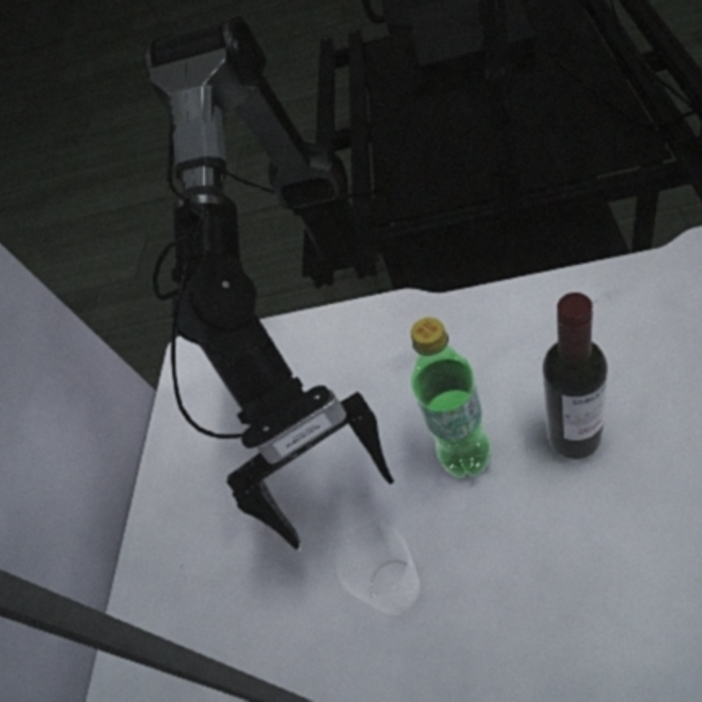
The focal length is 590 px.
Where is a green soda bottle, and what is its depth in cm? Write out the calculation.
Pixel: (436, 397)
Opposite edges: (422, 416), (478, 400)
Size in pixels = sqrt((478 - 422)^2 + (416 - 400)^2) = 58 px
True size ≈ 5.8 cm
Distance = focal length * true size / size in pixels = 590 * 5.8 / 58 = 59.0 cm
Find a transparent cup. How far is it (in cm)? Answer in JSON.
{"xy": [384, 556], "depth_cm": 63.6}
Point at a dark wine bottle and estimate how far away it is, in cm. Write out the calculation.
Pixel: (571, 394)
Opposite edges: (544, 388), (606, 388)
Size in pixels = 606 - 544 = 62 px
True size ≈ 5.7 cm
Distance = focal length * true size / size in pixels = 590 * 5.7 / 62 = 54.2 cm
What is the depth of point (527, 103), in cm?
113.2
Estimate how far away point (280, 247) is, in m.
2.221
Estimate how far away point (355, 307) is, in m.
0.893
